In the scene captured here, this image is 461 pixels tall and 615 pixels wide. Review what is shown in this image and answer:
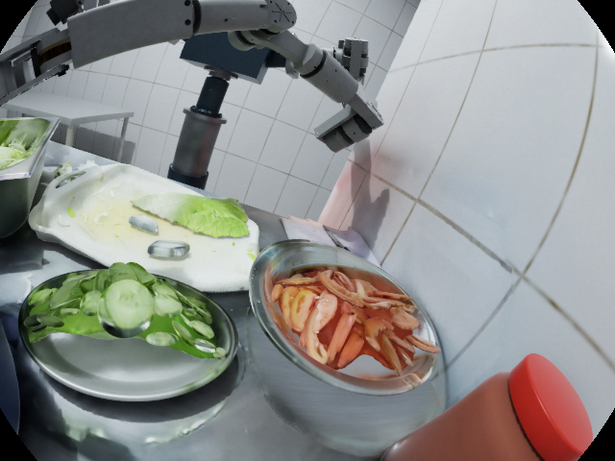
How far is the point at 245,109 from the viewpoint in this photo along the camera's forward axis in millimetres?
1560

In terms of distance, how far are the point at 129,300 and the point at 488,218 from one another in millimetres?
395

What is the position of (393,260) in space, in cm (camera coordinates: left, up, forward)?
(-16.5, -5.8, 44.7)

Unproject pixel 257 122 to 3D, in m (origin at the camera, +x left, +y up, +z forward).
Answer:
(0.361, 0.774, 1.611)

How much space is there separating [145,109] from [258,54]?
4.737 ft

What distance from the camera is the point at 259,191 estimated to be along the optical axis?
1848 mm

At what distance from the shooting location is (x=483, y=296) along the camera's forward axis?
24.7cm

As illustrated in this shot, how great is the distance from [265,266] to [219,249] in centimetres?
10.0

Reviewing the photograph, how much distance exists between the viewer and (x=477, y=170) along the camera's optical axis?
1.003 ft

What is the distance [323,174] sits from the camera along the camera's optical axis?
72.30 inches

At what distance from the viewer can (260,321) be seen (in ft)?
0.66

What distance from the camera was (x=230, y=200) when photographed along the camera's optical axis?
1.458ft

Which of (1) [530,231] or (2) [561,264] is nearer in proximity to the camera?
(2) [561,264]

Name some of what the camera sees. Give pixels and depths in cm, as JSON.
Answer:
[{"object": "cucumber slice", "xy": [134, 303], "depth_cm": 12.3}]

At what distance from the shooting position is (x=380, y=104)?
0.69 meters

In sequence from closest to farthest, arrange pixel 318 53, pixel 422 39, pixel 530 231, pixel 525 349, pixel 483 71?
pixel 525 349, pixel 530 231, pixel 318 53, pixel 483 71, pixel 422 39

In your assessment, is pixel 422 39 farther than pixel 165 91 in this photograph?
No

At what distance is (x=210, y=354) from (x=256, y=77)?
72.7cm
